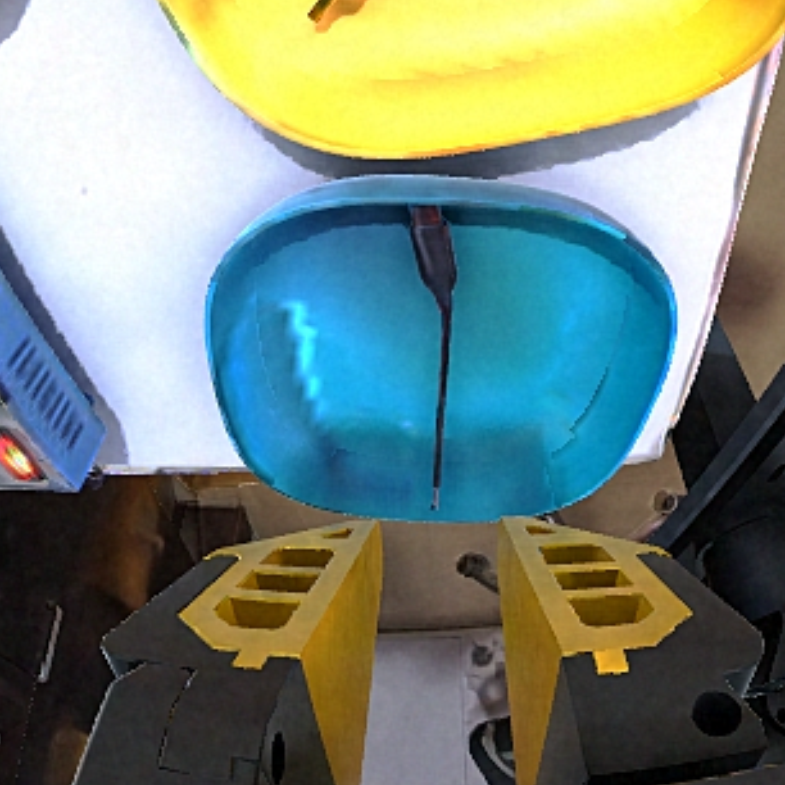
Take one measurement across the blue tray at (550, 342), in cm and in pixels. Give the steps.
True size: about 14.3 cm
Edges: (205, 336), (671, 362)
Apparent size = sqrt((671 - 205)^2 + (362 - 336)^2) = 467 px
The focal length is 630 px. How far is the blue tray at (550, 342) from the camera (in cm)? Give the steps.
Depth = focal length * true size / apparent size = 630 * 14.3 / 467 = 19.3 cm
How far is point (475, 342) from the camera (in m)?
0.214
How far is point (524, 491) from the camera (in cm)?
24.3
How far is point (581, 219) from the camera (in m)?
0.148
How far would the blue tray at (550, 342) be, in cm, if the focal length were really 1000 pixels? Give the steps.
Depth = focal length * true size / apparent size = 1000 * 14.3 / 467 = 30.6 cm
